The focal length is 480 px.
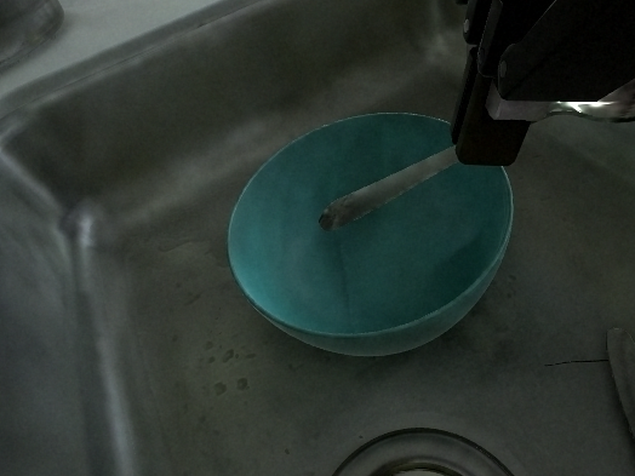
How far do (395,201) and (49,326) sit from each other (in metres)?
0.241

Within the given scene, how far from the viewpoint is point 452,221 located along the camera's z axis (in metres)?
0.331

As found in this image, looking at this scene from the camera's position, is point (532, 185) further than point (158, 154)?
No

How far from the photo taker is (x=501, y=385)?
0.273 m

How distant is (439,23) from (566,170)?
8.24 inches

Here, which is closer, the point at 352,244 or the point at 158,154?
the point at 352,244

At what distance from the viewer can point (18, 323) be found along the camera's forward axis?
0.898 ft

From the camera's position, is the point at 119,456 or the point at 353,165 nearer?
the point at 119,456

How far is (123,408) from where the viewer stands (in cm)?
30.8

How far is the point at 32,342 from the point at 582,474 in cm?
29.3

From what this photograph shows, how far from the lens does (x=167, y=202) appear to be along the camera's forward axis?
1.453 feet

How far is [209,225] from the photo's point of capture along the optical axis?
41.6cm

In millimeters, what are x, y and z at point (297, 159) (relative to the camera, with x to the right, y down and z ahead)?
(-14, -58, 346)

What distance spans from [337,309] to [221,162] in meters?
0.203

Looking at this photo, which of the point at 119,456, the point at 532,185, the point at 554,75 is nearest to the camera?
the point at 554,75

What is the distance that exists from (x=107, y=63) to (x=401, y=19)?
27.4cm

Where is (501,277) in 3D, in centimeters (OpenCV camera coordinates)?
(12.1, 2.6, 31.3)

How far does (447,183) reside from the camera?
0.333m

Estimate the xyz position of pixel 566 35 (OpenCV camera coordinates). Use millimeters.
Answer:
(51, -41, 92)

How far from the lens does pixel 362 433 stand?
28.1 cm

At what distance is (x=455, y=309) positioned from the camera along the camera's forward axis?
234 millimetres

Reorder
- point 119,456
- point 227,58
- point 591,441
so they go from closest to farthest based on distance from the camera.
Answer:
point 591,441 < point 119,456 < point 227,58

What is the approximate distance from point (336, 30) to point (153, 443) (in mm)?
363
